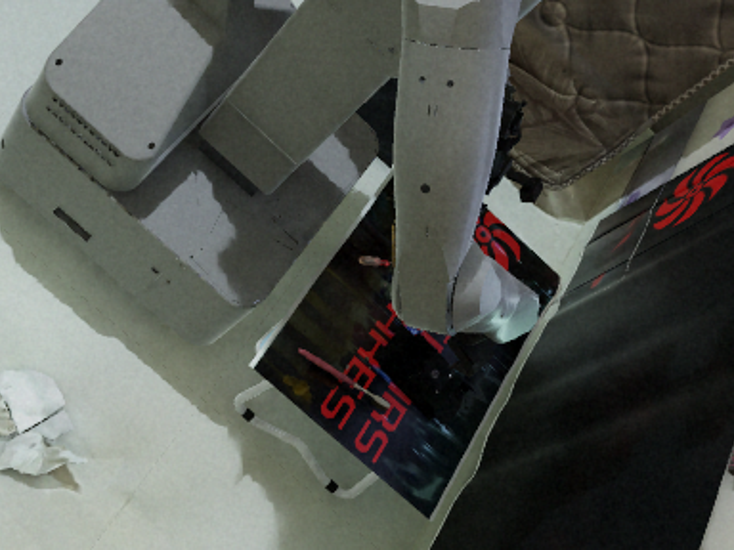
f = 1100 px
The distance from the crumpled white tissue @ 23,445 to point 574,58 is 4 feet.
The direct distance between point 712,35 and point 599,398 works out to 3 feet.
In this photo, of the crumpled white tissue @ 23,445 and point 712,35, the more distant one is point 712,35.
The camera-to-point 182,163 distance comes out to 6 feet.
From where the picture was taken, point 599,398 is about 6 feet away.
